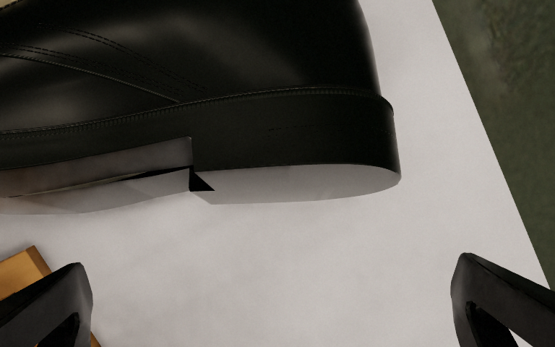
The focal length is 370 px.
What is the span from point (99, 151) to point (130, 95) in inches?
0.92

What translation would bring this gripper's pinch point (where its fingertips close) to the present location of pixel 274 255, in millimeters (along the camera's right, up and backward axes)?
(-1, -26, -147)

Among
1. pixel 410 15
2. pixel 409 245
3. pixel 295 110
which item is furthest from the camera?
pixel 409 245

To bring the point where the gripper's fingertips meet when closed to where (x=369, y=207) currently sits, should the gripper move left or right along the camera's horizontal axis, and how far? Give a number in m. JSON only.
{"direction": "right", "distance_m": 0.061}

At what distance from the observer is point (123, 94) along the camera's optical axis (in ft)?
0.446

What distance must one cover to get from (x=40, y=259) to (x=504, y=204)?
0.300m

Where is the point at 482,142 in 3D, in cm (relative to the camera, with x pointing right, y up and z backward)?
(13.1, 2.0, -23.8)

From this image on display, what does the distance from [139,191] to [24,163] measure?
0.061 meters

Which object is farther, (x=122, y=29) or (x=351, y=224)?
(x=351, y=224)

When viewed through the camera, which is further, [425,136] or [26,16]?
[425,136]

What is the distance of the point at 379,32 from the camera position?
0.222 m

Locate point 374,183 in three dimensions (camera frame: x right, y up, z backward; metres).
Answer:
(0.041, -0.004, -0.156)

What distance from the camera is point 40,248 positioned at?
0.234 m

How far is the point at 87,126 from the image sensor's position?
0.135m

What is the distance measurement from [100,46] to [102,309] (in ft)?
0.592

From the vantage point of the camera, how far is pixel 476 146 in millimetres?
238

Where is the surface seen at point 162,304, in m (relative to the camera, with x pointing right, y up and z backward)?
(-0.076, -0.086, -0.246)

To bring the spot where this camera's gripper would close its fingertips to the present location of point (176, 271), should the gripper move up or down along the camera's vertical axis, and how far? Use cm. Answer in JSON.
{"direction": "down", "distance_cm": 3.6}

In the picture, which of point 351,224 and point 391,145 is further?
point 351,224

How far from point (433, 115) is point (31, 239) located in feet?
0.862

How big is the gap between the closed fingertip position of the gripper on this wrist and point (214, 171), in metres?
0.046

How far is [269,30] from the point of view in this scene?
0.136 m

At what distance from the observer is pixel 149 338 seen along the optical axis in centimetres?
24.9

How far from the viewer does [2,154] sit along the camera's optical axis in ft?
0.432

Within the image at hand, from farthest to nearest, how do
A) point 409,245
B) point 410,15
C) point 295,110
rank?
1. point 409,245
2. point 410,15
3. point 295,110

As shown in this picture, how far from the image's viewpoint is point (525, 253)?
25.4 centimetres

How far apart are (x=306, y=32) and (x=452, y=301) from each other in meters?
0.101
